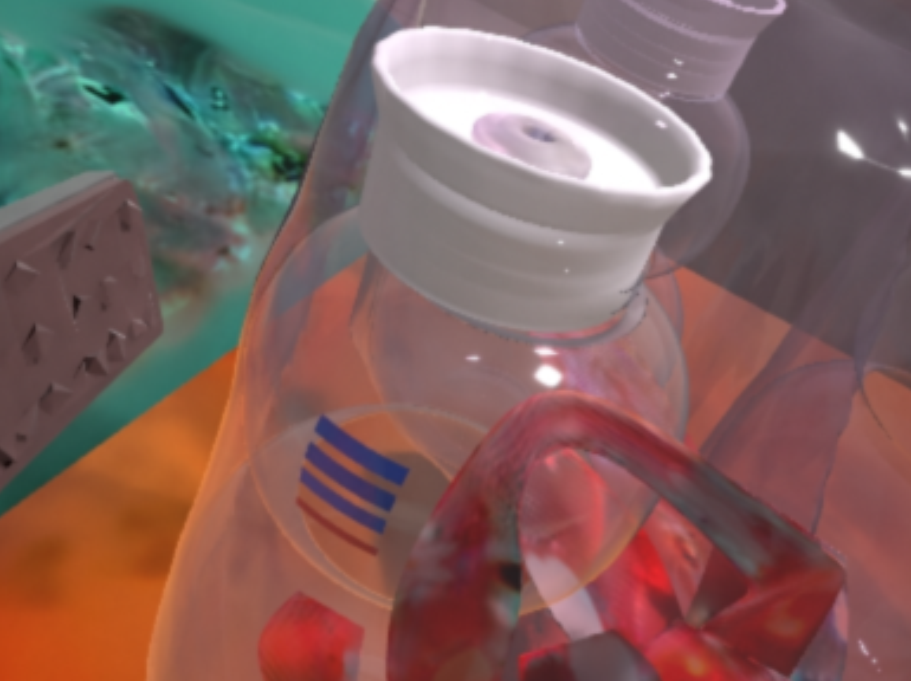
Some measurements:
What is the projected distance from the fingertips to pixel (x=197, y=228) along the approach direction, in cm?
Something like 29.6 cm.
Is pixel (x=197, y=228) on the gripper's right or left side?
Going by the photo, left.
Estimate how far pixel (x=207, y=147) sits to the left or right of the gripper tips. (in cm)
From here, 17.9 cm left.
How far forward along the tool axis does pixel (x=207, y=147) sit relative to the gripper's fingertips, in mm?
Approximately 333 mm.
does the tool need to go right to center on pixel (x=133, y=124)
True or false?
False.
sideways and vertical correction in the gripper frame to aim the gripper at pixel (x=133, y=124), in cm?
The sideways and vertical offset from the gripper's axis to pixel (x=133, y=124) is 21.2 cm left and 4.4 cm down.
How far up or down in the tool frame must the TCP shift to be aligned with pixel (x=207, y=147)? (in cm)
It's 5.8 cm down in the gripper's frame.
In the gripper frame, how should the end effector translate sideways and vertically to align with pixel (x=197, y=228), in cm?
Move the gripper 17.5 cm left and 9.2 cm down.
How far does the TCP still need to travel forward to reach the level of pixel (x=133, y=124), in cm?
Roughly 32.6 cm.
